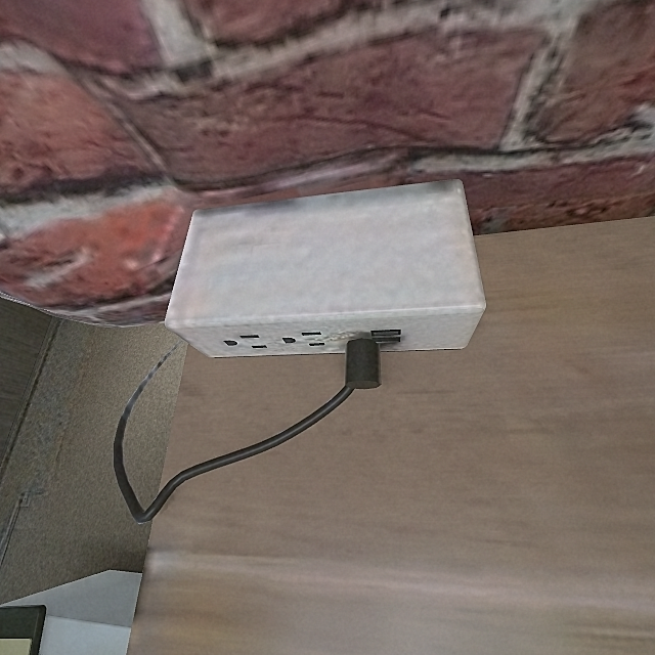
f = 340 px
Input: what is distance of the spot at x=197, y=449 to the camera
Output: Roughly 17.6 cm from the viewpoint.
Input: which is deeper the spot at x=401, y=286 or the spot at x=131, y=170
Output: It's the spot at x=131, y=170.
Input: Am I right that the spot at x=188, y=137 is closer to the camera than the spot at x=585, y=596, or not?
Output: no
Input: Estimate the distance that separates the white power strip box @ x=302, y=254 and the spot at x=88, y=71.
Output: Straight line: 11.1 cm.
